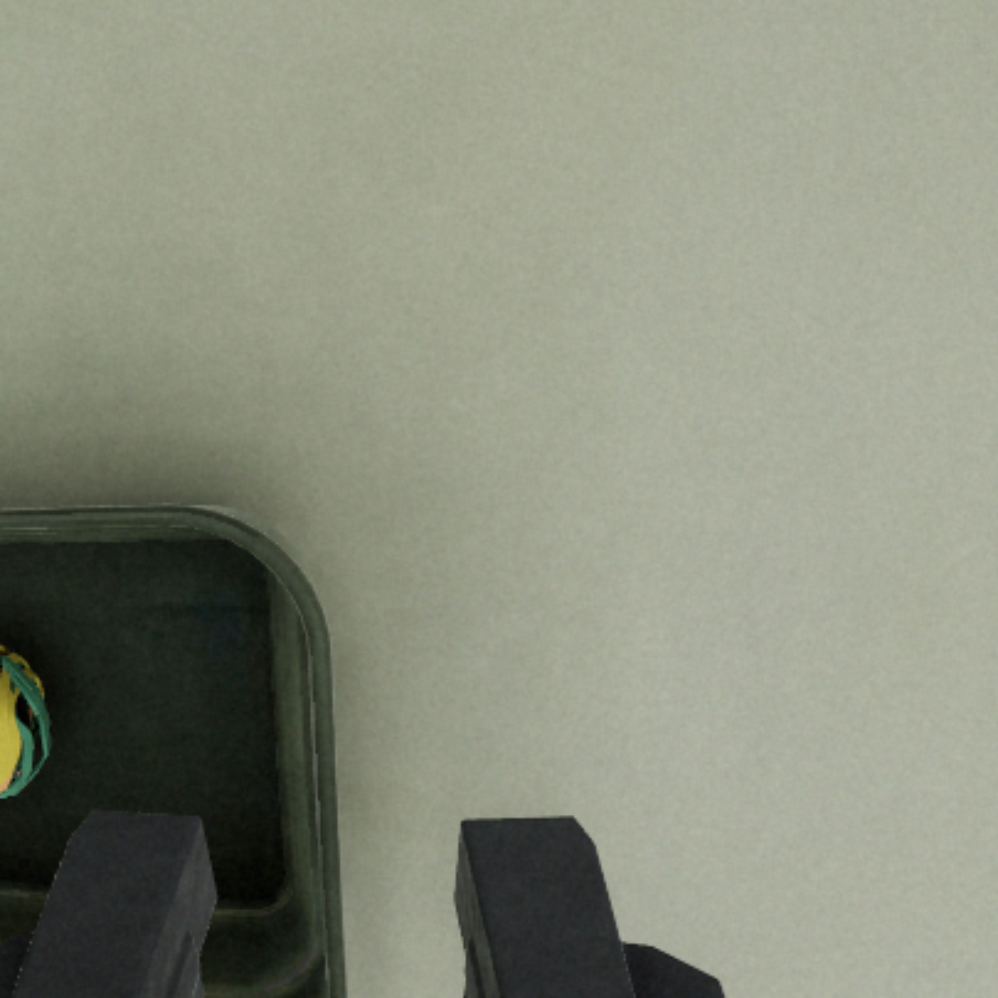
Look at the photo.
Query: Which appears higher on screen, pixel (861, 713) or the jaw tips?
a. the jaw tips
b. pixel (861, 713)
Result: b.
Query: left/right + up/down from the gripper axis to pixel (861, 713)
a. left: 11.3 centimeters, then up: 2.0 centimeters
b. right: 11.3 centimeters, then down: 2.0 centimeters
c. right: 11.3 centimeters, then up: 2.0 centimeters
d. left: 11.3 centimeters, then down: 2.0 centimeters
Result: b.
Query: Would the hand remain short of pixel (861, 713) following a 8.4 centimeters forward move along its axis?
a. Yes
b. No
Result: b.
